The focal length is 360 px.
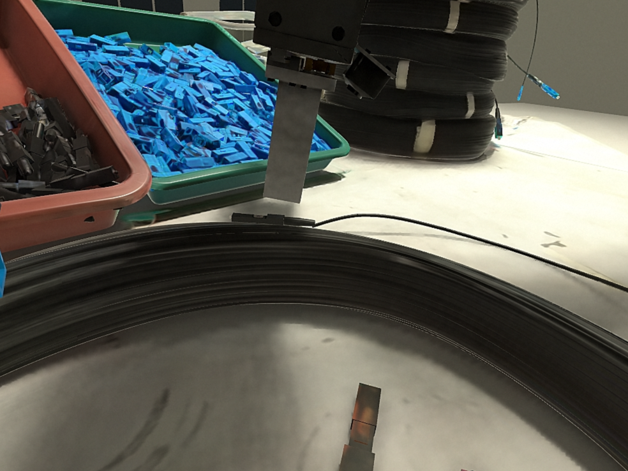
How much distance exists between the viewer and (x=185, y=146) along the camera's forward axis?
32.6cm

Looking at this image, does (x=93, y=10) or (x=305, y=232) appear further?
(x=93, y=10)

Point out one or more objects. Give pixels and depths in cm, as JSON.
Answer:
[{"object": "ring", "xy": [433, 73], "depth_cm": 46.1}, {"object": "black cable coil", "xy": [524, 343], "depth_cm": 13.8}, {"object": "connector", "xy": [366, 406], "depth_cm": 12.7}]

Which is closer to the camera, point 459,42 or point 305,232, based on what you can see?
point 305,232

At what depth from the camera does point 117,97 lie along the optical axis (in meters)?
0.340

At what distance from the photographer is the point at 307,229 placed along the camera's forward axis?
6.85 inches

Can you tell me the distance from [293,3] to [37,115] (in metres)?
0.254

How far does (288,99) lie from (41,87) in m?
0.251

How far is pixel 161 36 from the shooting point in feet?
1.556

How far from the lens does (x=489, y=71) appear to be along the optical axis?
0.477 m

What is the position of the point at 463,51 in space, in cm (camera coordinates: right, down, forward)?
(19.0, -23.5, 45.2)

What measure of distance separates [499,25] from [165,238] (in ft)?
1.629

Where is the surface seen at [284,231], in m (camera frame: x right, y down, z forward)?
(-0.014, -0.002, 0.170)

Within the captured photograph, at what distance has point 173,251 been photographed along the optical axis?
15.6 centimetres

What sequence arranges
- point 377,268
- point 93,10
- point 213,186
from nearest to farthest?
point 377,268 < point 213,186 < point 93,10

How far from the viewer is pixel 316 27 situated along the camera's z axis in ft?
0.484

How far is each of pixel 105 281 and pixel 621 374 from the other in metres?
0.187

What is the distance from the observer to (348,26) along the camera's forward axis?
0.147 metres
